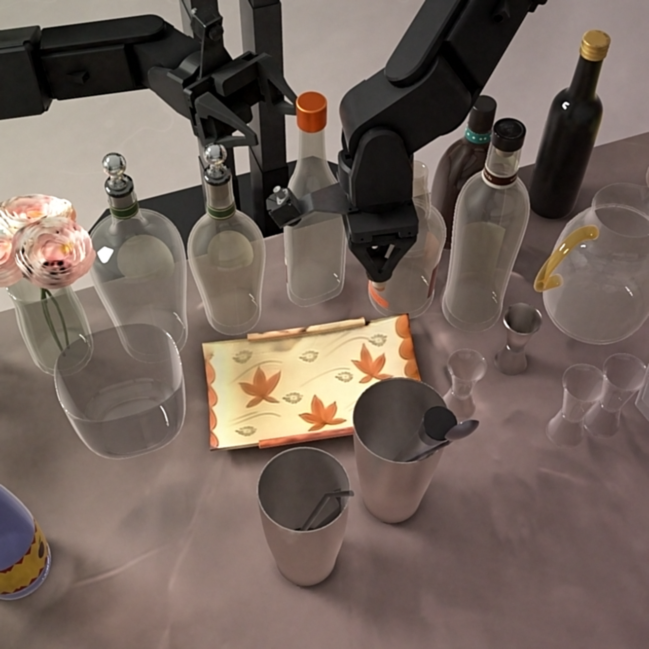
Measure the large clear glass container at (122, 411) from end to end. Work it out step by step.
True span ≈ 14.1 cm
Edges: (106, 328), (138, 455)
Span in pixels = √((138 − 106)² + (455 − 328)²) = 131 px
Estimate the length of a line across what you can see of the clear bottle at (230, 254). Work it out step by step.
True span ≈ 8.5 cm
Edges: (189, 262), (265, 249)
Span in pixels = √((265 − 189)² + (262 − 249)²) = 77 px
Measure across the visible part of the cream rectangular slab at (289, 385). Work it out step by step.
True span ≈ 24.2 cm
Edges: (209, 397), (417, 367)
Span in pixels = √((417 − 209)² + (397 − 367)²) = 210 px
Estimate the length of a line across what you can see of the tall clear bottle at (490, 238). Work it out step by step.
True span ≈ 7.5 cm
Edges: (452, 231), (520, 244)
Span in pixels = √((520 − 452)² + (244 − 231)²) = 69 px
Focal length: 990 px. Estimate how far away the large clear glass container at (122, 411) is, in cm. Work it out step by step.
Depth = focal length × true span / span in pixels = 990 × 14.1 / 131 = 106.6 cm
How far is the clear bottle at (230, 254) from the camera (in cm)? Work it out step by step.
Depth = focal length × true span / span in pixels = 990 × 8.5 / 77 = 109.3 cm
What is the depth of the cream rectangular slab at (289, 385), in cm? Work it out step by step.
Depth = focal length × true span / span in pixels = 990 × 24.2 / 210 = 114.1 cm
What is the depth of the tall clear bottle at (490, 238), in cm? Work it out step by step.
Depth = focal length × true span / span in pixels = 990 × 7.5 / 69 = 107.6 cm
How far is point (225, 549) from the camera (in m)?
1.035
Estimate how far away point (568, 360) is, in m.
1.174
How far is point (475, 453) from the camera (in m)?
1.102
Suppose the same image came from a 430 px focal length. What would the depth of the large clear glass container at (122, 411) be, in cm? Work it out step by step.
Depth = focal length × true span / span in pixels = 430 × 14.1 / 131 = 46.3 cm
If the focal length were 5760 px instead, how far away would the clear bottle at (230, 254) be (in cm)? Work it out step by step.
Depth = focal length × true span / span in pixels = 5760 × 8.5 / 77 = 635.8 cm
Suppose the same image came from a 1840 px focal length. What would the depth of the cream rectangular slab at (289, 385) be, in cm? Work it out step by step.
Depth = focal length × true span / span in pixels = 1840 × 24.2 / 210 = 212.0 cm
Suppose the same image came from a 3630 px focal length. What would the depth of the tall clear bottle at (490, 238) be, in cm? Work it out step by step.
Depth = focal length × true span / span in pixels = 3630 × 7.5 / 69 = 394.6 cm
